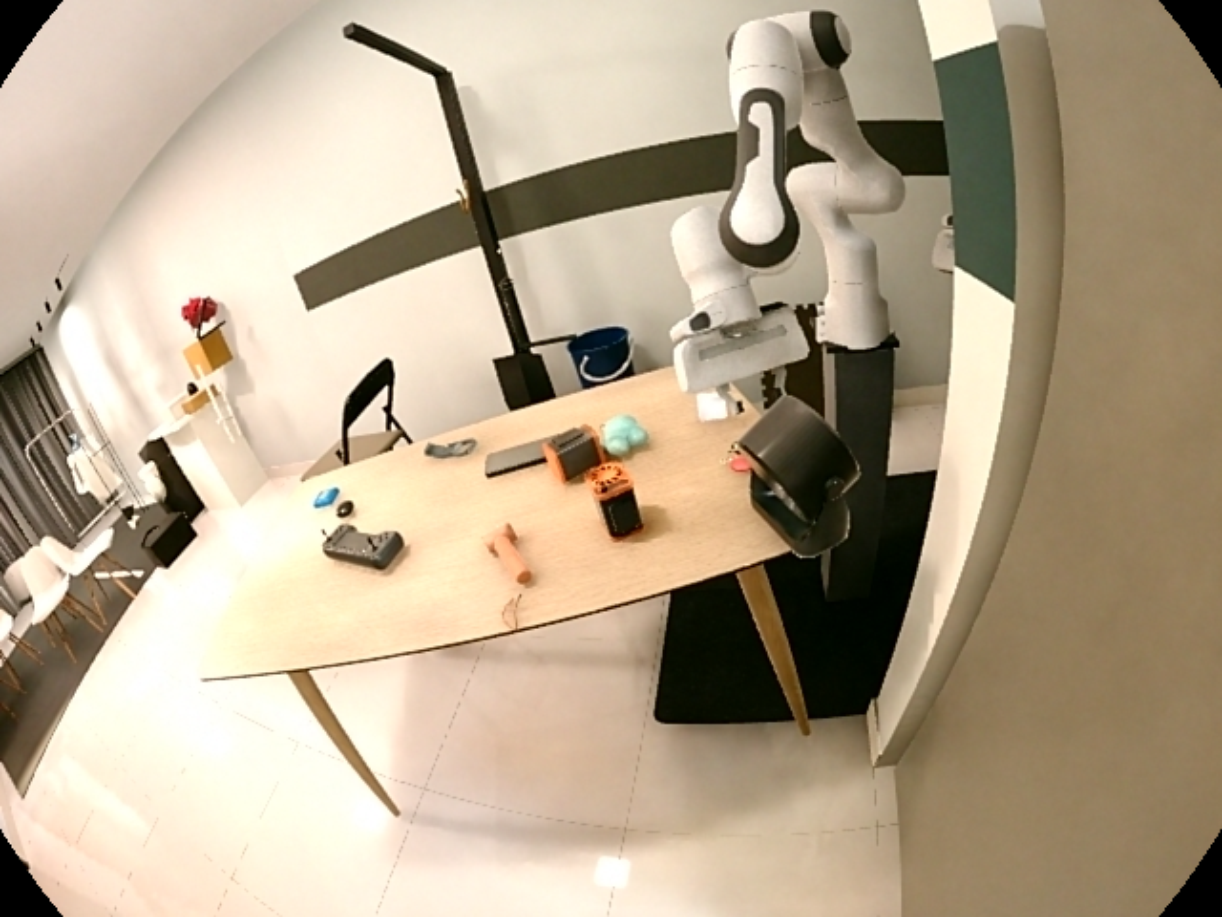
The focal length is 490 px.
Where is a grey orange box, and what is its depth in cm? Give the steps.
Position in the image: (571, 457)
Edge pixels: (550, 465), (599, 440)
Size in the image = sqrt((599 - 550)^2 + (465 - 440)^2) = 55 px
Physical size: about 10.0 cm
Depth = focal length * physical size / size in the image = 490 * 10.0 / 55 = 89.1 cm
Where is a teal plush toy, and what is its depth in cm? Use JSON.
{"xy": [615, 444], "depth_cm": 92.0}
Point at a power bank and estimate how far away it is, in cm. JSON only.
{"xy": [522, 455], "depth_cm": 99.9}
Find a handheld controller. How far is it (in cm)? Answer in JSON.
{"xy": [342, 547], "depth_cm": 83.2}
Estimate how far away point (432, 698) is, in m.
1.421
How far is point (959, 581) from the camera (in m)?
0.538
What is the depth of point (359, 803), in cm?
110.2
